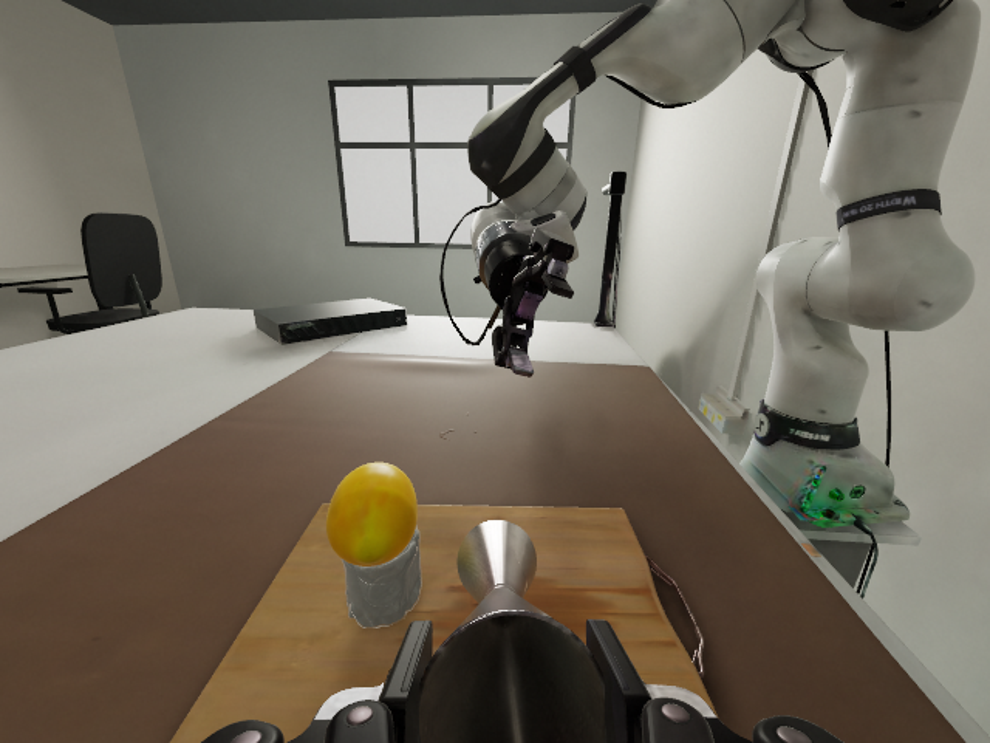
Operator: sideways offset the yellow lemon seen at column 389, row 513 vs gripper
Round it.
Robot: Left: 8 cm.
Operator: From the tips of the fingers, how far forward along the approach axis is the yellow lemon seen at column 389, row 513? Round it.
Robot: 15 cm.
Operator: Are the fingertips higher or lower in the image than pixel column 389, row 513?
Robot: Lower.
